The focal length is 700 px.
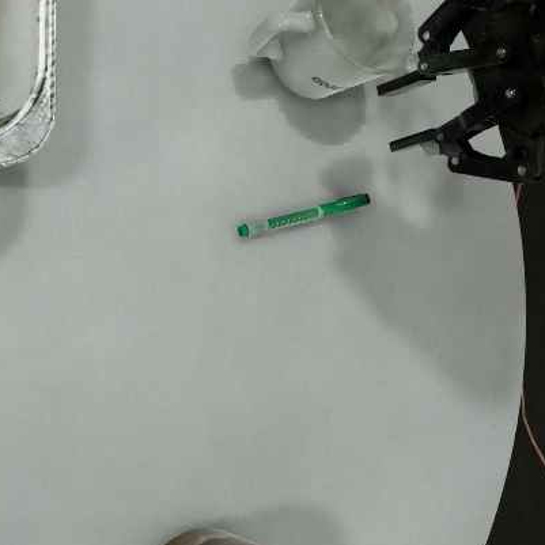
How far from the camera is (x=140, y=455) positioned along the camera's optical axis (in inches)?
19.19

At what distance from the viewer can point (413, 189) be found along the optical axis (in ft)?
2.121

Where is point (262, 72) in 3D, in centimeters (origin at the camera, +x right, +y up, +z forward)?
(-0.8, 16.5, 57.6)

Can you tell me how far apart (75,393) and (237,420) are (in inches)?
4.76

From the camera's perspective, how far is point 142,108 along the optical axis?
1.700 ft

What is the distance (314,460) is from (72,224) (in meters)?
0.256

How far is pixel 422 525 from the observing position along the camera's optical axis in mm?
603

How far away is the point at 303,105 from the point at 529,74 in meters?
0.221

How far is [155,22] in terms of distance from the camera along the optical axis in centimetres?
53.2

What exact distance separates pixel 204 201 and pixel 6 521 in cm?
25.0

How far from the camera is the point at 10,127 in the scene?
0.374 meters

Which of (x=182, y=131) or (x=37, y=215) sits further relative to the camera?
(x=182, y=131)

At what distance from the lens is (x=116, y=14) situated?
1.695ft

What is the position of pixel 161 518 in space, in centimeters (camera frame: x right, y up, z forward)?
(-7.5, -16.7, 49.0)

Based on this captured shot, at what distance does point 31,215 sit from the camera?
18.49 inches

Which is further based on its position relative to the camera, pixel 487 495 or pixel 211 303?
pixel 487 495

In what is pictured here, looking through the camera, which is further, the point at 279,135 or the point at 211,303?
the point at 279,135
